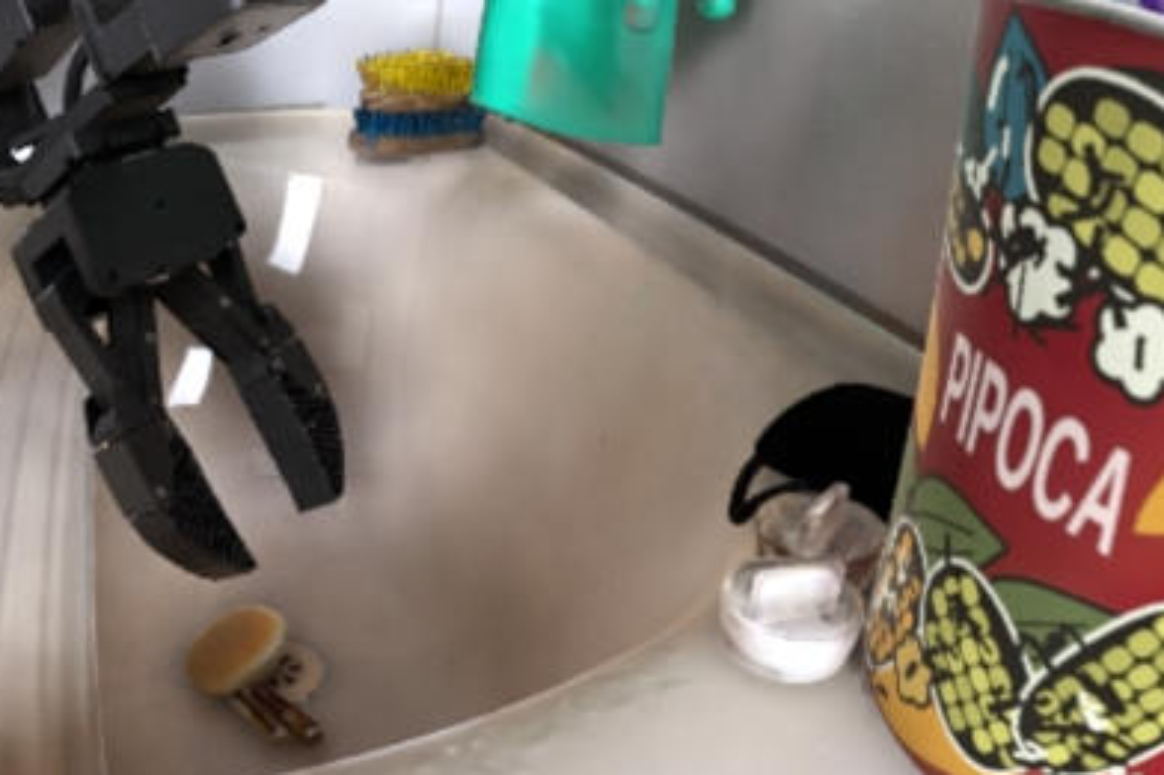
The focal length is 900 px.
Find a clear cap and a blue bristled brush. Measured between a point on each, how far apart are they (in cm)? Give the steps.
Clear cap: pixel (797, 619), depth ~ 22.1 cm
Blue bristled brush: pixel (458, 126), depth ~ 67.3 cm
Offset in the image plane ~ 34.1 cm
Depth offset = 67.3 - 22.1 = 45.2 cm
Total distance = sqrt(offset in the image plane**2 + depth offset**2) = sqrt(34.1**2 + 45.2**2) = 56.6 cm
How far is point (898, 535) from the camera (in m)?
0.198
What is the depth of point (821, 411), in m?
0.330
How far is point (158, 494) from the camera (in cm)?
29.0
